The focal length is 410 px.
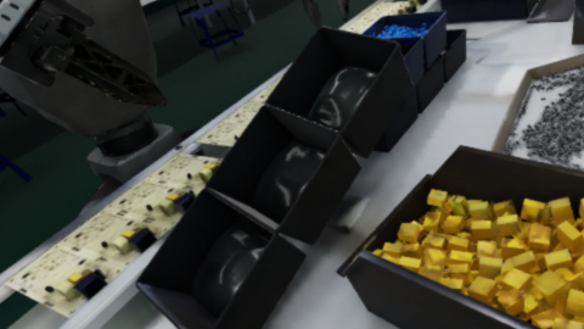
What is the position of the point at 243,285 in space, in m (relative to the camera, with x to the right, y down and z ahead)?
(-0.036, 0.109, 0.388)

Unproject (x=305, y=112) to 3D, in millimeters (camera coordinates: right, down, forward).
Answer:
(25, -63, 528)

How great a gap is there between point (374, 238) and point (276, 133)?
19.0 cm

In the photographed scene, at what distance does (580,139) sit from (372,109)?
0.832ft

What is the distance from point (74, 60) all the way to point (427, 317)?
330 mm

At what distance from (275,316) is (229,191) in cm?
14.7

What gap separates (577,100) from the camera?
0.489 meters

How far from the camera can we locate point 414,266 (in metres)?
0.319

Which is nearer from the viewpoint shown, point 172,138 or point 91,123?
point 91,123

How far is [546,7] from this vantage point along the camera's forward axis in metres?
0.855

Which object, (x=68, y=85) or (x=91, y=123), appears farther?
(x=91, y=123)

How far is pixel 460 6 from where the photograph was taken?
94.0 centimetres

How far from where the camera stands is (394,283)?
307mm

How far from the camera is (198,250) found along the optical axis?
498 millimetres

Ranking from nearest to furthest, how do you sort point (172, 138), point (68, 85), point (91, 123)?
point (68, 85), point (91, 123), point (172, 138)

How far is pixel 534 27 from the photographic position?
0.801 metres

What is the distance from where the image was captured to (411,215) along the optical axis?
41.2 centimetres
